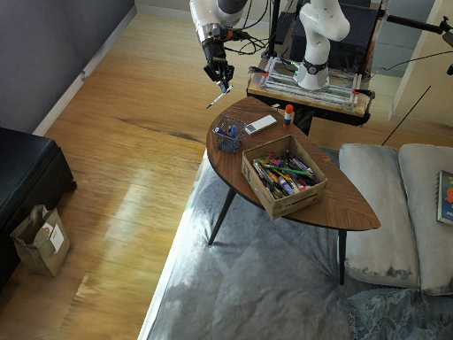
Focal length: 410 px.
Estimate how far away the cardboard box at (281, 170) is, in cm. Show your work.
Real size: about 25.8 cm
Endpoints: (264, 143), (304, 206)
Size in the image = sqrt((304 - 264)^2 + (206 - 143)^2) = 75 px
Depth = focal length * real size / size in the image = 410 * 25.8 / 75 = 141.0 cm
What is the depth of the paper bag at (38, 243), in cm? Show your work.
Real size: about 26.6 cm
Endpoints: (17, 252), (66, 233)
Size in the image = sqrt((66 - 17)^2 + (252 - 233)^2) = 53 px
Depth = focal length * real size / size in the image = 410 * 26.6 / 53 = 205.8 cm
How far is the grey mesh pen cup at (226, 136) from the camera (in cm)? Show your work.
Real size: about 12.9 cm
Endpoints: (222, 151), (233, 118)
Size in the image = sqrt((233 - 222)^2 + (151 - 118)^2) = 35 px
Depth = focal length * real size / size in the image = 410 * 12.9 / 35 = 151.1 cm
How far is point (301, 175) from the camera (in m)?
1.407
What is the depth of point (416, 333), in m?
1.461
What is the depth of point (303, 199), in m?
1.320
